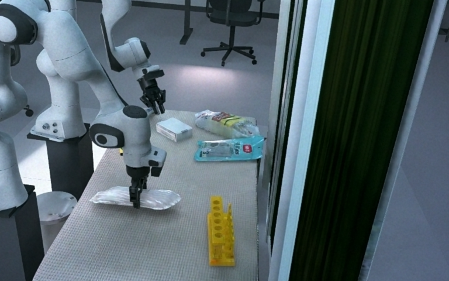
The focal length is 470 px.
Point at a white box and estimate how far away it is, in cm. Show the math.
Position in the image: (166, 126)
Edges: (159, 121), (188, 137)
Span in pixels = √((188 - 159)² + (137 - 121)²) = 33 px
True span ≈ 14.8 cm
Depth = focal length × true span / span in pixels = 470 × 14.8 / 33 = 210.8 cm
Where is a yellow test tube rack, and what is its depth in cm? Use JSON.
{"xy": [221, 247], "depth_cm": 136.0}
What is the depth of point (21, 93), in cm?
146.0
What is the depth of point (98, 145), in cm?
140.2
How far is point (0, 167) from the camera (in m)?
1.461
